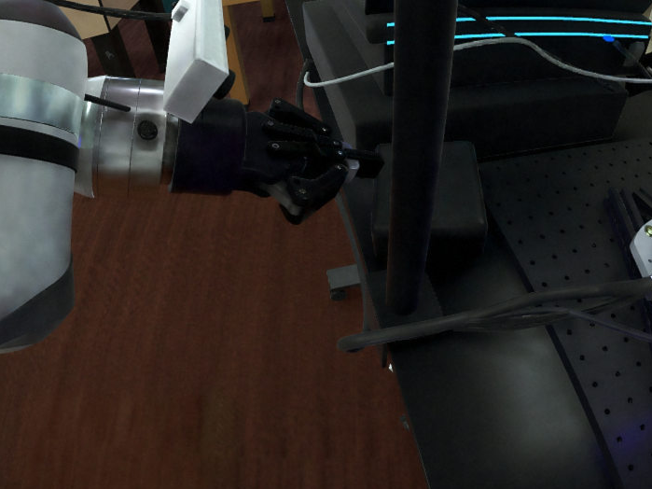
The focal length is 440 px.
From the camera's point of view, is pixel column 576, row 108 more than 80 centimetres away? no
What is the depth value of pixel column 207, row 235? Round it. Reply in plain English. Looking through the camera, pixel column 207, row 235 is about 153 centimetres away.
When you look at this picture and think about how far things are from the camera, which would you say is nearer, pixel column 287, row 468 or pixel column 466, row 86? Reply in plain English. Looking at pixel column 287, row 468 and pixel column 466, row 86, what sits nearer the lens is pixel column 466, row 86.
